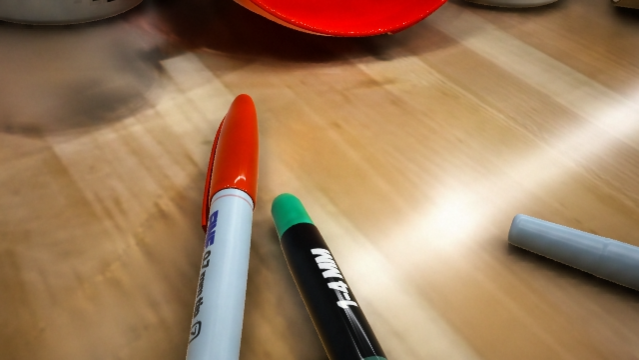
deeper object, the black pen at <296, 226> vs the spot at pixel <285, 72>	The spot at pixel <285, 72>.
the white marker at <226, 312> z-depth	137mm.
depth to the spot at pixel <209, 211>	173mm.
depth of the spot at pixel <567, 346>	151mm.
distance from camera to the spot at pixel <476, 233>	181mm.
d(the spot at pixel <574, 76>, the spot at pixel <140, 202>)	173mm.
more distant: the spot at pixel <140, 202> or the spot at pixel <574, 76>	The spot at pixel <574, 76>.
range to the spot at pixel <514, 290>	164mm.
